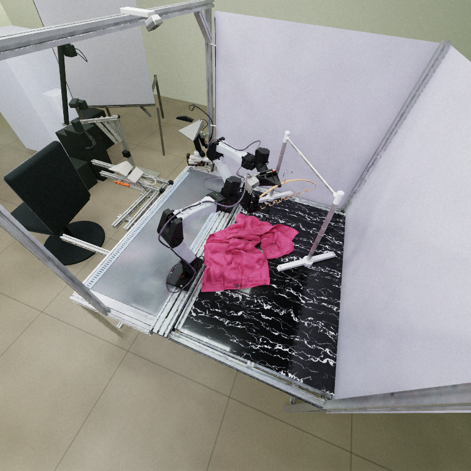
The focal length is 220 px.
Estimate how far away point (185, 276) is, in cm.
116.9
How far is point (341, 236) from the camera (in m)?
1.452
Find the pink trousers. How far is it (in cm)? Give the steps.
Position in the image: (224, 267)
Edge pixels: (204, 251), (280, 256)
Size in the image = sqrt((280 - 204)**2 + (256 - 251)**2) = 76 px
True size ~ 44.6 cm
Distance = focal length * true size / size in the image = 220 * 44.6 / 76 = 129.1 cm
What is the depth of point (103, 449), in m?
1.309
